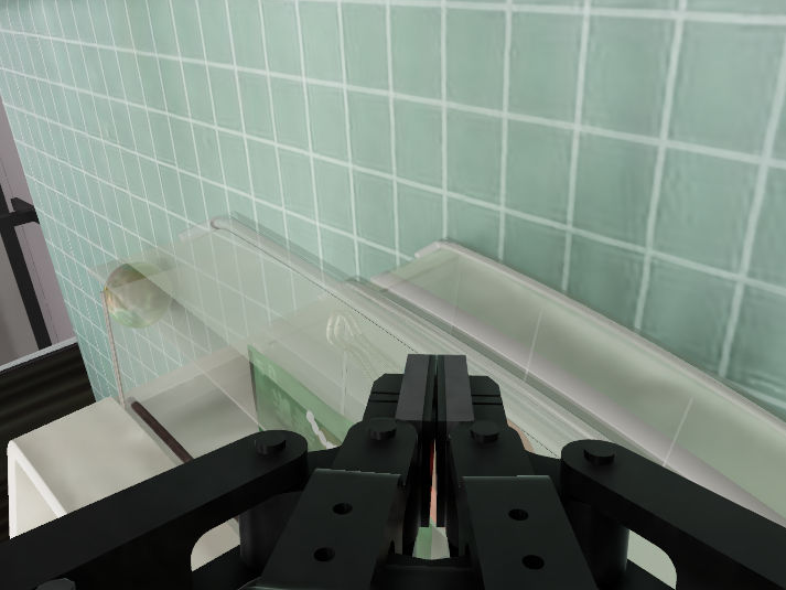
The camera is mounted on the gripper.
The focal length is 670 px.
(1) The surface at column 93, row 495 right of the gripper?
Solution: No
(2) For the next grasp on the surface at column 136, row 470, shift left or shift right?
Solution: Left
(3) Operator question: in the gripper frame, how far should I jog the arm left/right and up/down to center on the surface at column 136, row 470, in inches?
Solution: 3.7 in left and 1.8 in down
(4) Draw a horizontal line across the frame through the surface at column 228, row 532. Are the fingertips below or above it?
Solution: Above
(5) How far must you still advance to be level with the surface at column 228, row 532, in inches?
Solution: 1.0 in
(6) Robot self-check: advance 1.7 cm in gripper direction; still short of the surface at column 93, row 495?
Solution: Yes
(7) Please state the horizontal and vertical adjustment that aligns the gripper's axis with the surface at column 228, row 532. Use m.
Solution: 0.060 m left and 0.053 m down
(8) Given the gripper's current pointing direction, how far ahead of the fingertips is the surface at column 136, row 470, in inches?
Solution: 1.8 in
